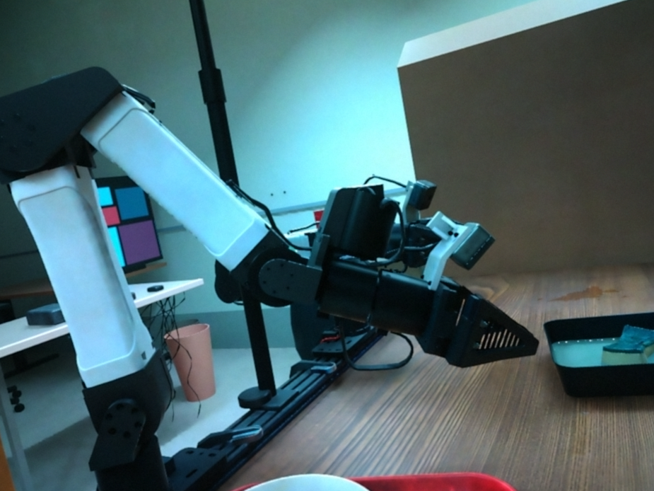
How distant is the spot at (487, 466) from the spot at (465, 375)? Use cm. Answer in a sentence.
The estimated distance from the spot at (487, 466) to the spot at (465, 375) is 23.3 centimetres.

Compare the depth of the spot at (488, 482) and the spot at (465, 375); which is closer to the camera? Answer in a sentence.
Between the spot at (488, 482) and the spot at (465, 375), the lens is nearest to the spot at (488, 482).

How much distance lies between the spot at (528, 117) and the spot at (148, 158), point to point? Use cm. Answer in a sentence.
The spot at (148, 158) lies at a distance from the spot at (528, 117) of about 103.7 centimetres.

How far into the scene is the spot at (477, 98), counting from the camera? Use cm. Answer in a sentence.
Relative to the camera, the spot at (477, 98) sits at a depth of 127.1 centimetres.

